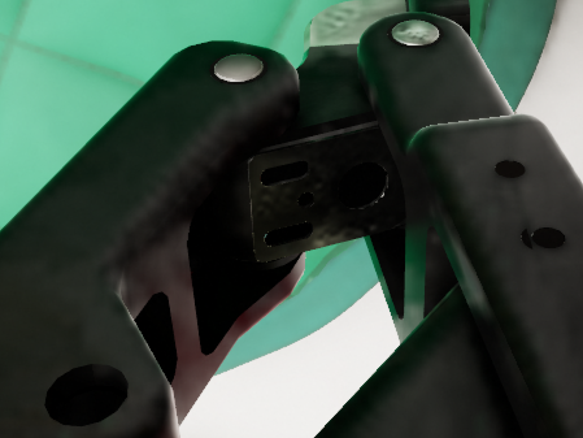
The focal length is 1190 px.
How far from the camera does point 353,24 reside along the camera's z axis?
0.439 ft

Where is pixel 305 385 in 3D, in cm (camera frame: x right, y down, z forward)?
(0.3, 3.3, 23.6)

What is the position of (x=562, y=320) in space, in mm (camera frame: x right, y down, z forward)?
(19, 7, 81)

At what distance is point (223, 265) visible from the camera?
0.129 metres

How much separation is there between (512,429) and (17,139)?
12.5 cm

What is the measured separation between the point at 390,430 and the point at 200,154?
0.035 m

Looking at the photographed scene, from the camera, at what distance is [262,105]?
0.114 meters

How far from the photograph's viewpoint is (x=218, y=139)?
11.0cm

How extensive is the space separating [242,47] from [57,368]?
4.7 centimetres

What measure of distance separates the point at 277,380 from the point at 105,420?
155 millimetres

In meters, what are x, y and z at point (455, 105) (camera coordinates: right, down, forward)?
(0.015, -0.011, 0.110)

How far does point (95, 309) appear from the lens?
91mm

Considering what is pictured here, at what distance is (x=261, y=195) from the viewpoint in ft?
0.392

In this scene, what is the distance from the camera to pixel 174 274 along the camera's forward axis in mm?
106

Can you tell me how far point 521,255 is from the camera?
0.086 m

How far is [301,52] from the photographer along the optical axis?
18.1cm

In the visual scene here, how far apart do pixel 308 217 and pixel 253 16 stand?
6.2 centimetres

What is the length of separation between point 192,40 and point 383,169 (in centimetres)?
6.5
